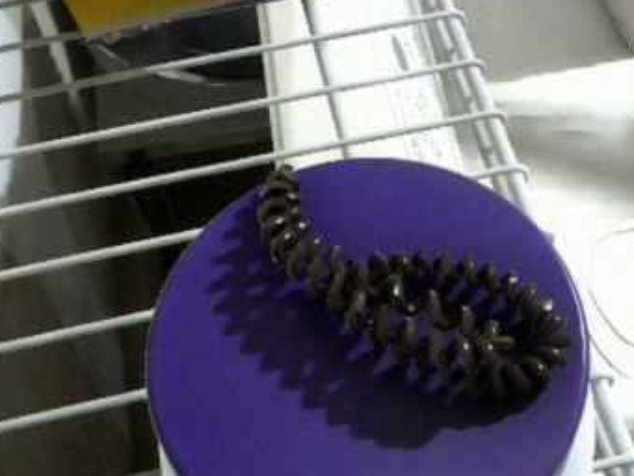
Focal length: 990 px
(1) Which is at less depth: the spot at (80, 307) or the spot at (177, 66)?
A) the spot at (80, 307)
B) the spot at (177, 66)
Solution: B
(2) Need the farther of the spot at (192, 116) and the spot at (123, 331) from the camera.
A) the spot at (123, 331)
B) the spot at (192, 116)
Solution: A
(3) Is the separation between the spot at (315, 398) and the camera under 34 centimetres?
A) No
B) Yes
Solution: B
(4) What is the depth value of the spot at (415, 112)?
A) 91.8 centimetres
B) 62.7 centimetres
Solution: B
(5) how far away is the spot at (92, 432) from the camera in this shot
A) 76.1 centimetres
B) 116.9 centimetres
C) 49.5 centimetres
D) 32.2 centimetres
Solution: B
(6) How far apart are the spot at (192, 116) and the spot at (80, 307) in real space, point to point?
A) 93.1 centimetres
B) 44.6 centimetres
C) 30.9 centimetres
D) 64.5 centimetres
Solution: A
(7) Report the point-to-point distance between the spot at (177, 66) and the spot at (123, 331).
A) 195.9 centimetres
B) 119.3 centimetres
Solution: B
